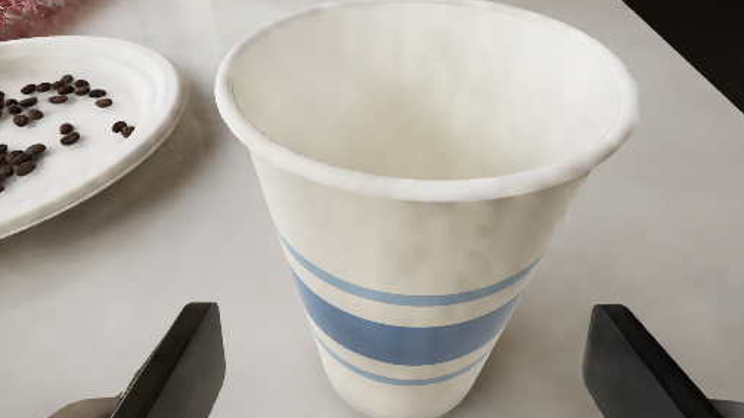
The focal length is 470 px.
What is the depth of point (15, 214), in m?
0.198
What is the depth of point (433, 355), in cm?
11.8
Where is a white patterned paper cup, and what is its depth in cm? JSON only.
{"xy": [443, 146], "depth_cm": 16.0}
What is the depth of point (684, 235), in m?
0.223
